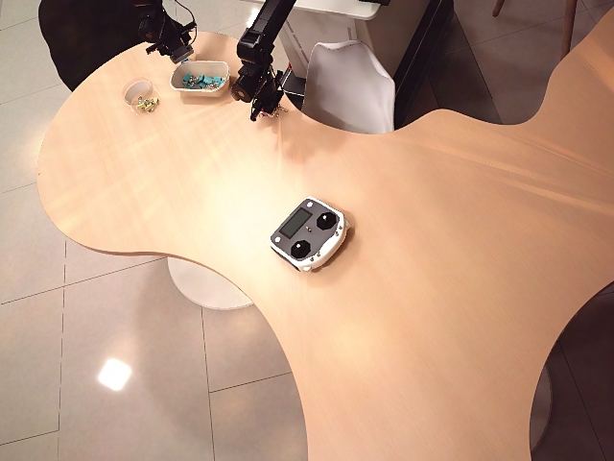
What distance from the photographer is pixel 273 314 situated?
1.470 m

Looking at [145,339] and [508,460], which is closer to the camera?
[508,460]

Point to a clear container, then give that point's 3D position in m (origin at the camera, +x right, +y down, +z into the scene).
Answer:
[144,88], at (-0.510, -0.444, 1.927)

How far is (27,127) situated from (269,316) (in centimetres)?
229.5

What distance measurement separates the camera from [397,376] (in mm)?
1327

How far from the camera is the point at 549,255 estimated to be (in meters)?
1.367

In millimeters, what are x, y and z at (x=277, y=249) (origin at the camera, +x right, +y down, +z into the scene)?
(-71, 46, 1497)

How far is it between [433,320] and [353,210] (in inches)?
13.75

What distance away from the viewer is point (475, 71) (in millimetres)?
2604

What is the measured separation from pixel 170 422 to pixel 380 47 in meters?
1.579

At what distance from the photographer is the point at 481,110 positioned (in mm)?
2505

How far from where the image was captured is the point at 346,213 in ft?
5.083

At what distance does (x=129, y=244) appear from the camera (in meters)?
1.678

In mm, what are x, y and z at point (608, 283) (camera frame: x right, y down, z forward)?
(641, 113, 1306)

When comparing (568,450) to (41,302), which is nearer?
(568,450)

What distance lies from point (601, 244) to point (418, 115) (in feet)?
4.390

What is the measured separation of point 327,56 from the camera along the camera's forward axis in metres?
1.795
